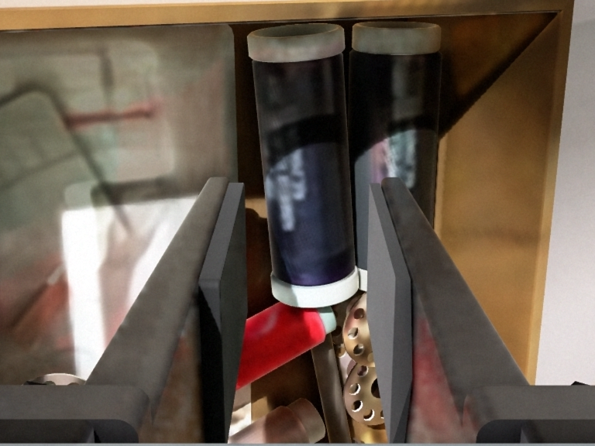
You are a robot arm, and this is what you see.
How far into the scene is the navy thread spool @ x=306, y=225, counting from the camera? Use a full sentence.
From the lens, the navy thread spool @ x=306, y=225 is about 172 millimeters away.
What distance is the spot at pixel x=534, y=346 from the camera at? Use a full sentence.
The camera is separated from the spot at pixel x=534, y=346 by 166 millimeters.
Where along the depth axis is the spot at pixel x=521, y=381, counting from the camera? Use a full sentence.
The scene depth at the spot at pixel x=521, y=381 is 87 millimeters.
What's the distance from my viewpoint to the spot at pixel x=214, y=161? Use a full sentence.
Looking through the camera, the spot at pixel x=214, y=161 is about 174 millimeters away.
How far away does the spot at pixel x=342, y=218 sit from the point where this was shot? Use a full sentence.
From the viewpoint of this photo, the spot at pixel x=342, y=218 is 175 millimeters away.
How far is the spot at pixel x=342, y=70 from the spot at pixel x=342, y=218? Use a full sentence.
A straight line from the spot at pixel x=342, y=70 to the spot at pixel x=342, y=218 would be 30 millimeters long.
